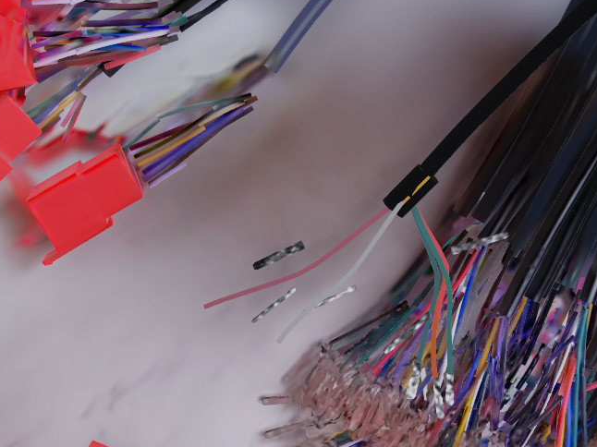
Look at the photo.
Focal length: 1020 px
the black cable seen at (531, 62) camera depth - 27.3 centimeters
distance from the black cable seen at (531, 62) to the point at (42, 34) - 12.7 centimeters
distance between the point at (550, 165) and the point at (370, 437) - 10.1 centimeters
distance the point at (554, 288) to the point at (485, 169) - 4.1 centimeters
